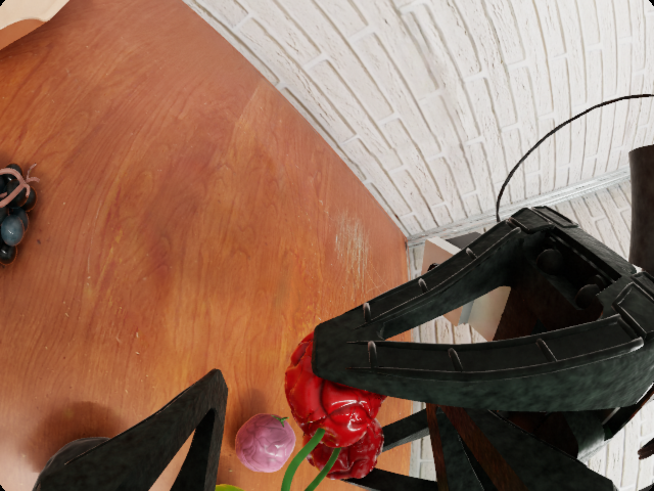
- How far does the camera sit from the pink round produce seen at (251,445) in centimeters? Answer in JSON.
- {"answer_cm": 18.5}
- What distance separates the spot at pixel (231,57) from the camera in centimeters? Answer in JSON.
- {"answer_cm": 35.6}
- Please compare the spot at pixel (214,132) and the spot at pixel (34,316) and say which is nearer to the camera. Answer in JSON.
- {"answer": "spot at pixel (34,316)"}
- Tell me how far into the scene the spot at pixel (556,51) sits, measured from the camera. Answer in centimeters. Answer in JSON.
- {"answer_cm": 28.9}
